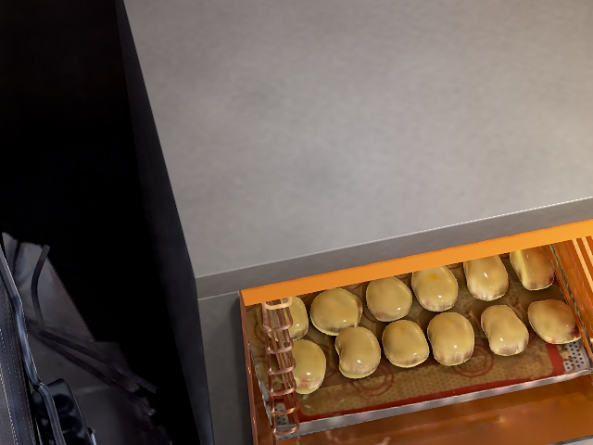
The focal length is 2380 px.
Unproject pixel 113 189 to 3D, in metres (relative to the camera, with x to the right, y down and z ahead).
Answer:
(-0.225, -0.041, 2.928)

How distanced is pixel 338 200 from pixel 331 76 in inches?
6.42

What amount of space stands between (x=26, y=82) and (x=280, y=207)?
725 mm

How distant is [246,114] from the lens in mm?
2331

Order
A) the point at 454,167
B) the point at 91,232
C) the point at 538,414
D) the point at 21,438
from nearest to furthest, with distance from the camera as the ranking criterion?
1. the point at 21,438
2. the point at 454,167
3. the point at 538,414
4. the point at 91,232

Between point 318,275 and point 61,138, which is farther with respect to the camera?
point 61,138

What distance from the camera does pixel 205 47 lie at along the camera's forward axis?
239.3cm

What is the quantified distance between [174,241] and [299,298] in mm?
249

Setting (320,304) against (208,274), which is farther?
(320,304)

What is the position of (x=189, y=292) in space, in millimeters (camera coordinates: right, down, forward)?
(-104, 68, 2306)

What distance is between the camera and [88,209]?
2910 millimetres

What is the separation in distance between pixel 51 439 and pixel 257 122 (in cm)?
42.1

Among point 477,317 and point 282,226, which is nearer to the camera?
point 282,226

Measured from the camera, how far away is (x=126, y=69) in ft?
8.587

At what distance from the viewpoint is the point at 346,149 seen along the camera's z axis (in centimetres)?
229.6

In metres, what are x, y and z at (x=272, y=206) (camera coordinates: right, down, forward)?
(-0.022, -0.015, 2.253)

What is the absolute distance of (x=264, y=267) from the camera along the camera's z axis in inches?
87.10

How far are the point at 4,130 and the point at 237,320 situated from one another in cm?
77.1

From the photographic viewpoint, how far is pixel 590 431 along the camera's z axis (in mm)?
2520

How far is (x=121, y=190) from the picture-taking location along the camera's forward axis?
115.22 inches

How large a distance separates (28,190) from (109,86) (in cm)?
16.3

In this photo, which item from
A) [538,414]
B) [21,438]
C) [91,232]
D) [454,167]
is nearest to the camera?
[21,438]

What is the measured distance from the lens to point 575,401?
254.6 cm
